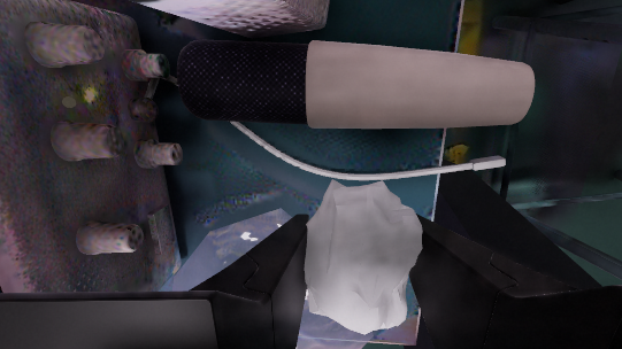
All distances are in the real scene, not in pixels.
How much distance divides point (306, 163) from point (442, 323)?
0.110 meters

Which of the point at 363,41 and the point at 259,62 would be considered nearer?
the point at 259,62

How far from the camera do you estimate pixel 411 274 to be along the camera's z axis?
0.320 feet

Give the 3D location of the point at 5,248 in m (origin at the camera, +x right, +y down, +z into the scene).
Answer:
(-0.084, 0.021, 0.101)

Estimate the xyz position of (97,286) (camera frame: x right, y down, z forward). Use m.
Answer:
(-0.080, 0.043, 0.133)

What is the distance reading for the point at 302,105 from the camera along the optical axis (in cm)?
13.6

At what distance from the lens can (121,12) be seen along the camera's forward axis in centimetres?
16.9

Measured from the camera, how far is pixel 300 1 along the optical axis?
4.75 inches

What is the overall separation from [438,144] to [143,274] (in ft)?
0.499

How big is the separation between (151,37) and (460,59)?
0.138 metres

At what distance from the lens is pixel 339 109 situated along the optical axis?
13.5 centimetres

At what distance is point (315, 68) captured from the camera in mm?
131

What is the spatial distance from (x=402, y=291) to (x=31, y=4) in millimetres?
138

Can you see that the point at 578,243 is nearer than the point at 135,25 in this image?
No

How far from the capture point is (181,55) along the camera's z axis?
0.460 ft

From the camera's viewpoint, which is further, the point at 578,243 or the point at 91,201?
the point at 578,243

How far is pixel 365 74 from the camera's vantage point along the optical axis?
0.425ft
